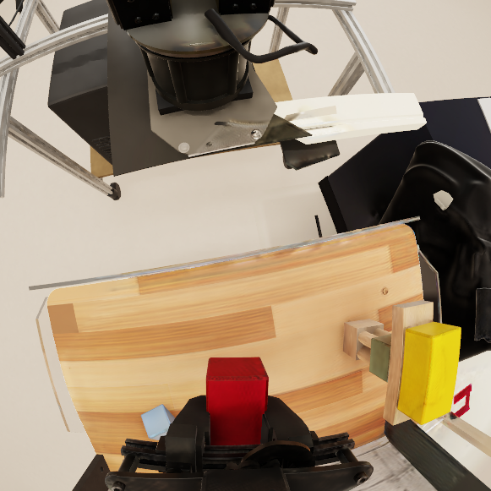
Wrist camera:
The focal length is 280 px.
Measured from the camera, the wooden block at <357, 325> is 22.1 centimetres away.
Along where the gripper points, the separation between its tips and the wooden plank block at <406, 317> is 1.0 centimetres.
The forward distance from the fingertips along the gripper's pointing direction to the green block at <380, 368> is 3.4 centimetres.
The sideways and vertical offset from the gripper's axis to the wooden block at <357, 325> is 11.7 centimetres right and 2.5 centimetres up.
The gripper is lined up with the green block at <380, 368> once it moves 11.1 centimetres right and 0.3 centimetres up.
